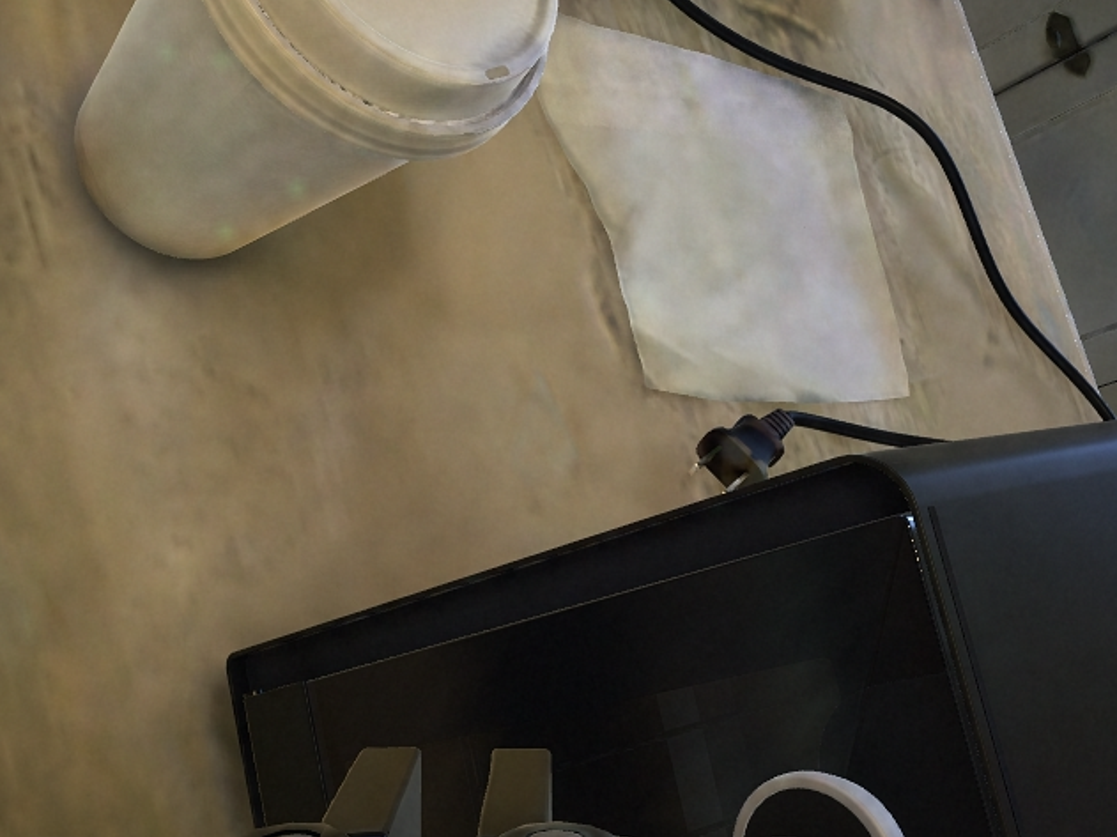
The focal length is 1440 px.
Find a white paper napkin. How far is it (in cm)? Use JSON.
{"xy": [677, 147], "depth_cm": 53.2}
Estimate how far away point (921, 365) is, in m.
0.588
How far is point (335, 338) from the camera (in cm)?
41.5
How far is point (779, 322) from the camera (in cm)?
53.9
